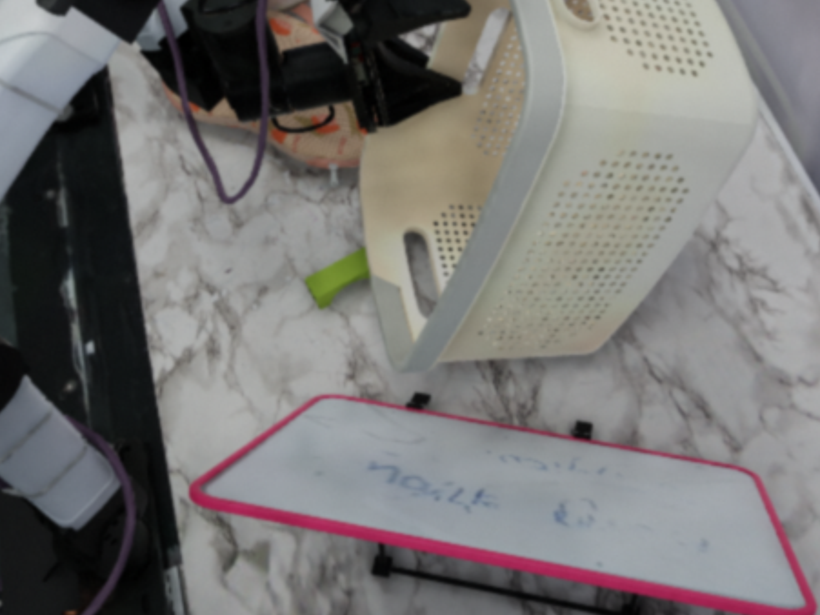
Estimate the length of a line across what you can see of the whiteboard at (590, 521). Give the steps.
Actual span ~ 40.9 cm
Edges: (238, 450), (799, 564)
Span in pixels = sqrt((799 - 238)**2 + (564 - 450)**2) = 572 px
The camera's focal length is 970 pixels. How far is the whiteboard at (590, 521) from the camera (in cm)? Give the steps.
Distance = focal length * actual span / span in pixels = 970 * 40.9 / 572 = 69.4 cm
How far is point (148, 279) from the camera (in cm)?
101.6
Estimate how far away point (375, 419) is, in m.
0.85
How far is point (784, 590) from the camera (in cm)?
60.9
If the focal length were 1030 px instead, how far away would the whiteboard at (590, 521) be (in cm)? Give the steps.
Distance = focal length * actual span / span in pixels = 1030 * 40.9 / 572 = 73.6 cm
